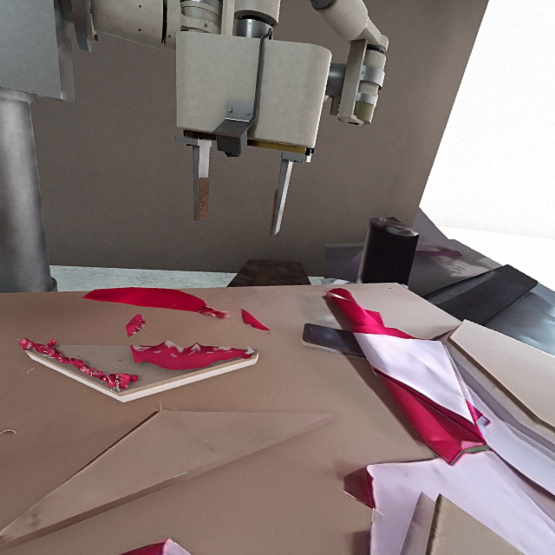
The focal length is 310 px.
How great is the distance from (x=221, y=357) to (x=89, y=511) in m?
0.226

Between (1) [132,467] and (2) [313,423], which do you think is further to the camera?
(2) [313,423]

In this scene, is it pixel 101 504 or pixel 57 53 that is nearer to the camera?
pixel 101 504

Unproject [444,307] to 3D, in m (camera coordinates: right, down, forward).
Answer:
(0.834, 0.149, 1.535)

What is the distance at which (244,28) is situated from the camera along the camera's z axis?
0.924 feet

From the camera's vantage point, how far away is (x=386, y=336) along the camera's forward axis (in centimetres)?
60.0

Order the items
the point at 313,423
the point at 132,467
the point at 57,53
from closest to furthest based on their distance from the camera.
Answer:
the point at 132,467 < the point at 313,423 < the point at 57,53

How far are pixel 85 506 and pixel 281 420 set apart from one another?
0.209 m

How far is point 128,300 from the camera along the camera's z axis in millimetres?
609

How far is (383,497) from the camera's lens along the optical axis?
329mm

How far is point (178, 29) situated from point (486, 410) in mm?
864

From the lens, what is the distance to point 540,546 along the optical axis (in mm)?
310

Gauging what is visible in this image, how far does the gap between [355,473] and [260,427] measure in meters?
0.120

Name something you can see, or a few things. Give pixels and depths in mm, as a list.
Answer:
- flat brown triangular cutout (149, 452): 318 mm
- black phone (346, 342): 588 mm
- black upright block (381, 254): 1686 mm
- angular board (133, 378): 393 mm

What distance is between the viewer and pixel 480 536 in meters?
0.278

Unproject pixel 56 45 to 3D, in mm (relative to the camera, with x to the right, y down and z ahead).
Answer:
(-360, -379, 502)

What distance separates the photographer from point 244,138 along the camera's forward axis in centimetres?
29.4

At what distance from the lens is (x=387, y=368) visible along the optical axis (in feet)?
1.660
